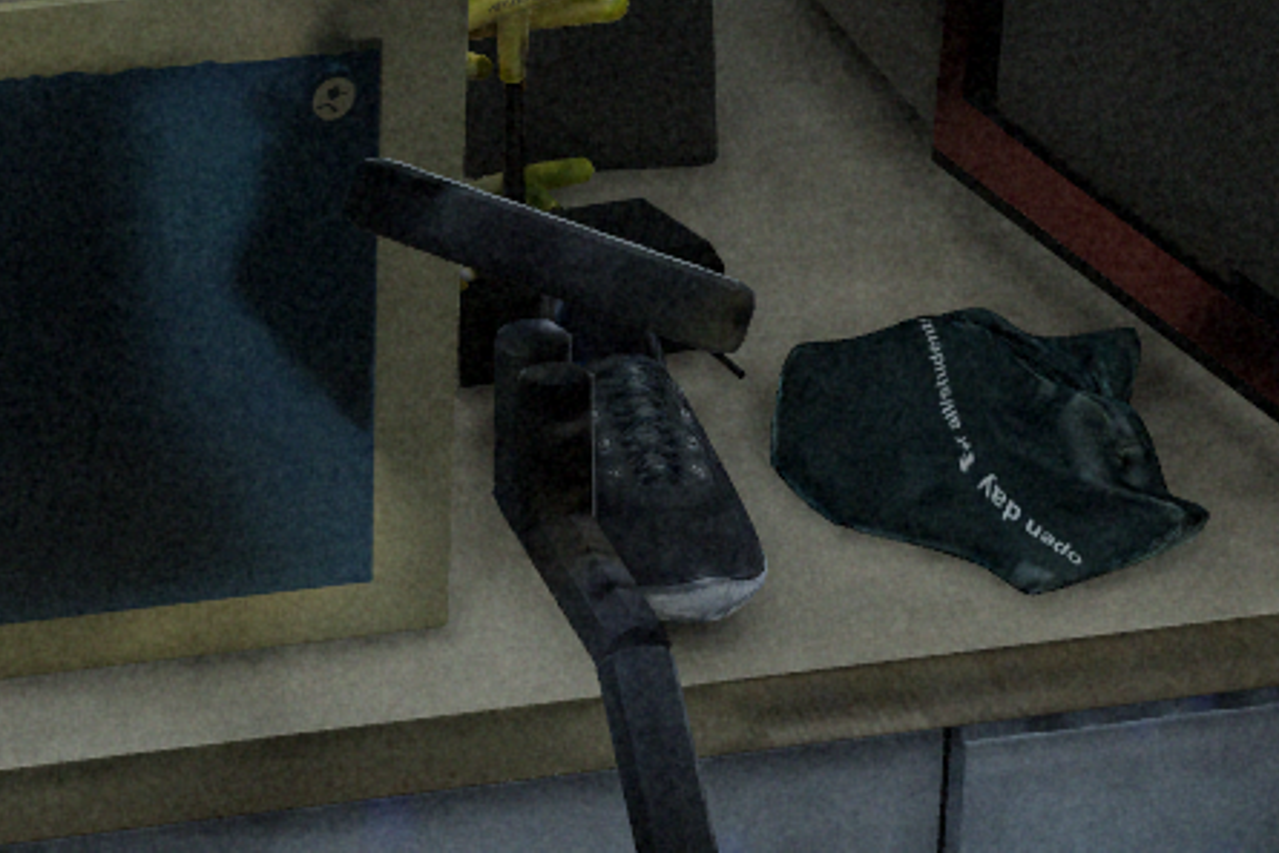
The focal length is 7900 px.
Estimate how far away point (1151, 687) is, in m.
3.48
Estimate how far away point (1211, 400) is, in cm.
364.7
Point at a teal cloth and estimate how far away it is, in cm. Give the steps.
Pixel: (1004, 469)
Edge pixels: (796, 496), (1140, 419)
Size in pixels = √((1140 − 796)² + (496 − 419)²) = 353 px
Physical size ≈ 15.8 cm
Depth = focal length × physical size / size in pixels = 7900 × 15.8 / 353 = 353.6 cm
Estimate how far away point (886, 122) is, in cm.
389.6
